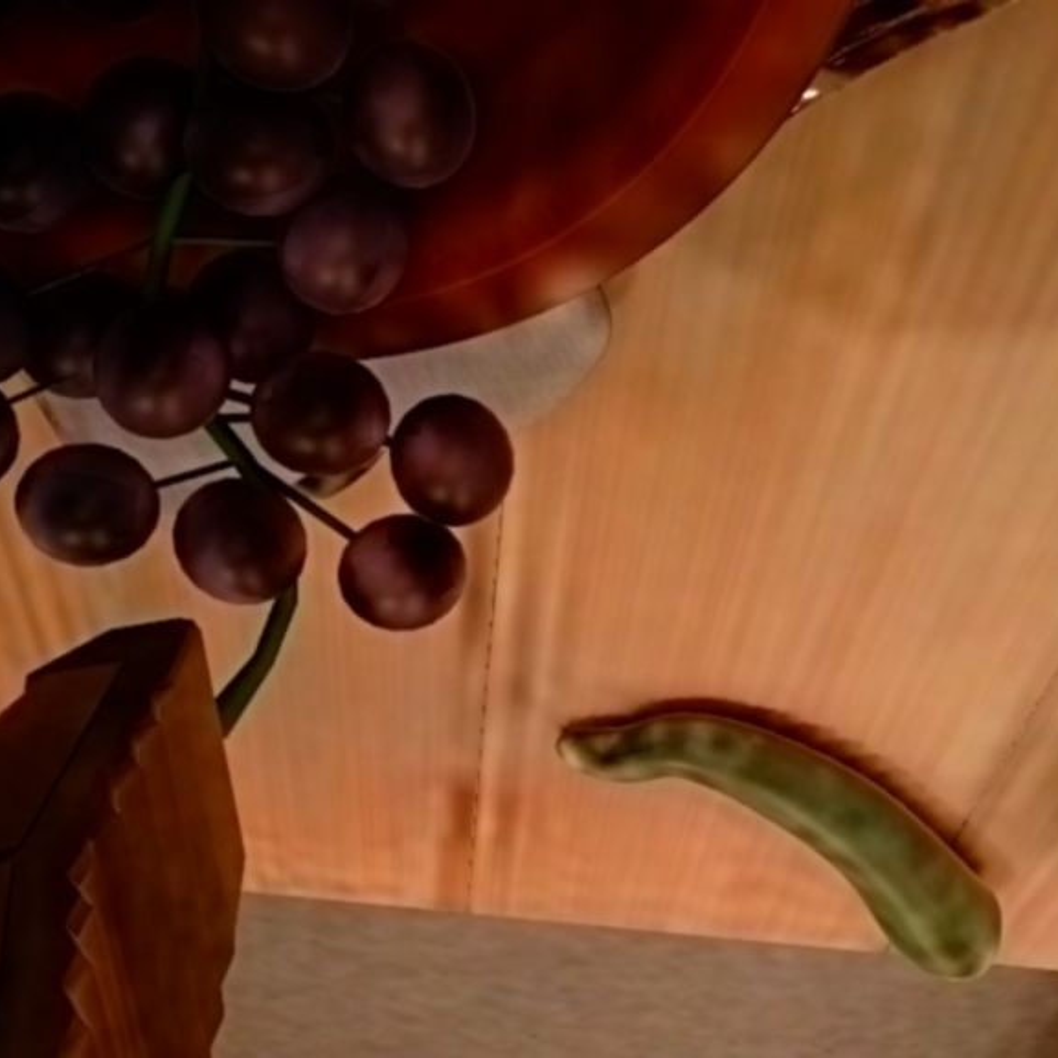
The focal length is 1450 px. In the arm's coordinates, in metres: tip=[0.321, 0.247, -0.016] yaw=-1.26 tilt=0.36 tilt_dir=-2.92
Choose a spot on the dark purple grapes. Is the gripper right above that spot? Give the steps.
Dark purple grapes: pixel (414, 142)
Spot straight below the gripper: (701, 212)
Gap right in the image ~ -0.034 m
Gap up in the image ~ 0.013 m
Image right, in the arm's axes = (cos(yaw), sin(yaw)) = (cos(-1.26), sin(-1.26)) = (0.306, -0.952)
Image up, in the arm's axes = (-sin(yaw), cos(yaw)) = (0.952, 0.306)
Move = gap right * image right + gap up * image up = -0.034 * (0.306, -0.952) + 0.013 * (0.952, 0.306) = (0.002, 0.036) m
Goal = tip + move = (0.321, 0.247) + (0.002, 0.036) = (0.323, 0.283) m
Length of the move = sqrt(0.002**2 + 0.036**2) = 0.036 m
Lined up (within 0.02 m)? 0.036 >= 0.02, so no
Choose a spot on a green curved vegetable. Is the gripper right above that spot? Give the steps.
Green curved vegetable: pixel (717, 755)
Spot straight below the gripper: (701, 212)
Gap right in the image ~ 0.003 m
Gap up in the image ~ -0.219 m
Image right, in the arm's axes = (cos(yaw), sin(yaw)) = (cos(-1.26), sin(-1.26)) = (0.306, -0.952)
Image up, in the arm's axes = (-sin(yaw), cos(yaw)) = (0.952, 0.306)
Move = gap right * image right + gap up * image up = 0.003 * (0.306, -0.952) + (-0.219) * (0.952, 0.306) = (-0.208, -0.070) m
Goal = tip + move = (0.321, 0.247) + (-0.208, -0.070) = (0.113, 0.177) m
Length of the move = sqrt((-0.208)**2 + (-0.070)**2) = 0.219 m
Lined up (within 0.02 m)? 0.219 >= 0.02, so no
